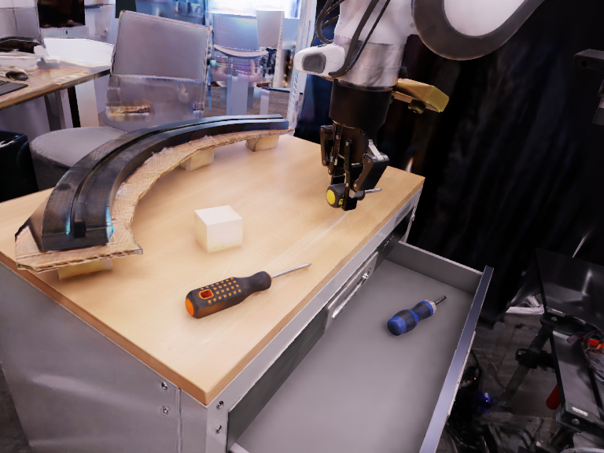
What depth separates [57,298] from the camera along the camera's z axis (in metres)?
0.456

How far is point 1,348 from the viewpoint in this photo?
0.639m

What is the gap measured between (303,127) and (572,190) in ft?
3.677

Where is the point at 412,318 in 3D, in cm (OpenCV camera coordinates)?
(20.5, 17.2, 74.9)

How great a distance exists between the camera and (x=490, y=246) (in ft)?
5.589

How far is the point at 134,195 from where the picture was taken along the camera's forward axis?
0.545m

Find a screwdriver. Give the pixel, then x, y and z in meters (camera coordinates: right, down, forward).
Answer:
[335, 193], at (0.048, -0.047, 0.578)

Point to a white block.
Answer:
[219,222]

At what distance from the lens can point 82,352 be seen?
0.475 meters

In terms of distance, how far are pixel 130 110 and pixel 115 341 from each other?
6.073 feet

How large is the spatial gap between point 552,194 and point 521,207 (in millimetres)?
123

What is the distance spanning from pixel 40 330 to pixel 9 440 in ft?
3.057

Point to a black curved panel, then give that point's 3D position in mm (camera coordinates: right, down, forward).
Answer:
[114,189], at (-244, -48, 524)

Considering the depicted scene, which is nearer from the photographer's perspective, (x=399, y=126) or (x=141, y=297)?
(x=141, y=297)

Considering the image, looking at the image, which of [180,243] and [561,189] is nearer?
[180,243]

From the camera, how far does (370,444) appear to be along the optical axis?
0.561 metres

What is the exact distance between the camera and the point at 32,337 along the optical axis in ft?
1.790

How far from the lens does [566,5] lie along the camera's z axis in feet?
4.100

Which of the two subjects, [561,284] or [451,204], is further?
[451,204]

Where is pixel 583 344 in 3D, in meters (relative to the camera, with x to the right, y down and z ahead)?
(0.480, 0.201, 0.688)
